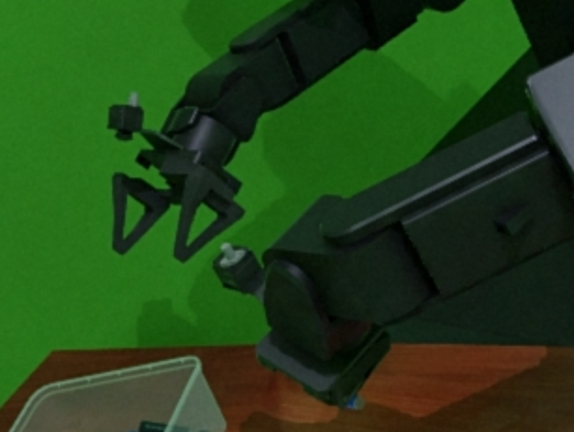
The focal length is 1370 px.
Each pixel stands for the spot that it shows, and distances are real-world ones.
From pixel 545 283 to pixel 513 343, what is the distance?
7.5 centimetres

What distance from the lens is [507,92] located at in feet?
5.490

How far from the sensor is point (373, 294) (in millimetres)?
865

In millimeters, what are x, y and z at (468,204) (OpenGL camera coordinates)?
(111, 7, -838)

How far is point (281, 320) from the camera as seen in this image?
0.949m

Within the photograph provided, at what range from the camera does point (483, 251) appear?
2.800 ft

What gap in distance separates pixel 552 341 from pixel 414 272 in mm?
416

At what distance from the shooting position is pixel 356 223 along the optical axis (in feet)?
2.792

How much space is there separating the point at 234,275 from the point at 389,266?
19.1 centimetres

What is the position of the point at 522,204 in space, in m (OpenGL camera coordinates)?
(0.145, 0.007, -0.840)

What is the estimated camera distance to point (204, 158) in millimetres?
1316

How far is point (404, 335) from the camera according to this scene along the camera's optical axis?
1.416 meters

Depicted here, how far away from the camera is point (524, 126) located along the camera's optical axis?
845 mm

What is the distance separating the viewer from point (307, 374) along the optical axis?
3.161 feet

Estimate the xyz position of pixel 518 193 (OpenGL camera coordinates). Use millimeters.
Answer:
(142, 14, -837)
